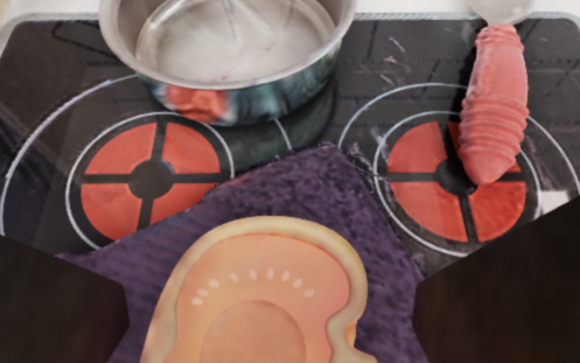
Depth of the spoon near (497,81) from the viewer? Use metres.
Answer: around 0.140 metres
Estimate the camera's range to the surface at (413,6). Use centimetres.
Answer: around 18.8 centimetres
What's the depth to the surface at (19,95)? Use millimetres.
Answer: around 157 millimetres
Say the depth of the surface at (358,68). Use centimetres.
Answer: around 16.3 centimetres
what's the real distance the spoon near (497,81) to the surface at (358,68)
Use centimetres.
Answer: around 5.5 centimetres
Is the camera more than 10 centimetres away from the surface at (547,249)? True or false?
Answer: false
